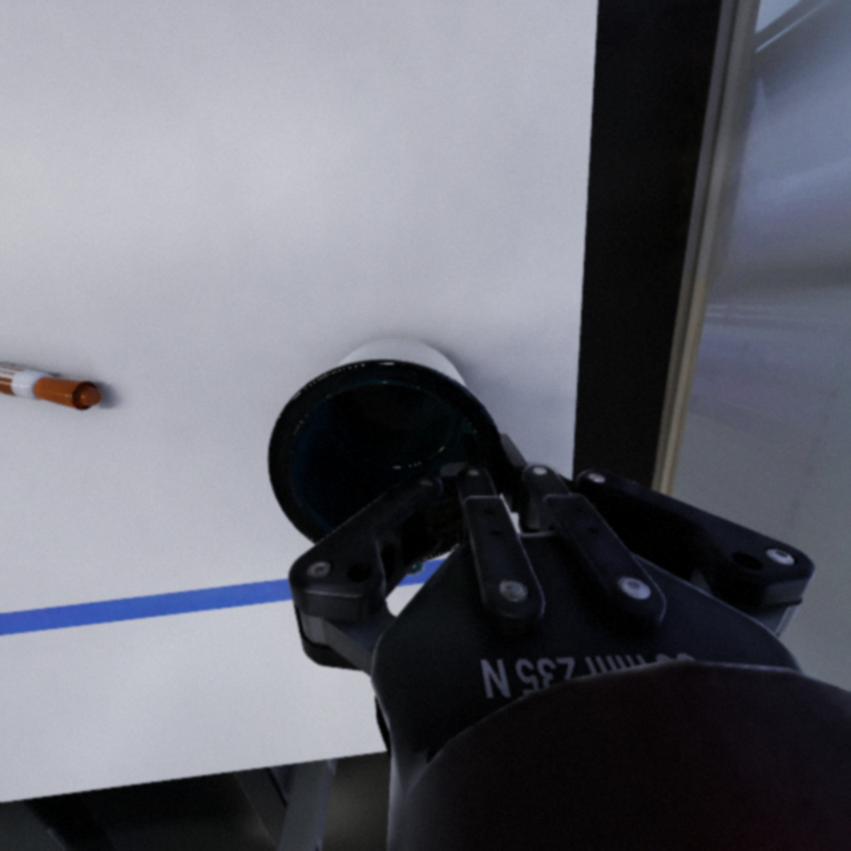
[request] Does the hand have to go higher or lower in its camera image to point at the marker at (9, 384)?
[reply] up
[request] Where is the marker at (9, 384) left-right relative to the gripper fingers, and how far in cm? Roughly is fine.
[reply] 27 to the left
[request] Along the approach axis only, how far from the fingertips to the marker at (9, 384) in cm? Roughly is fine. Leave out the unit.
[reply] 4
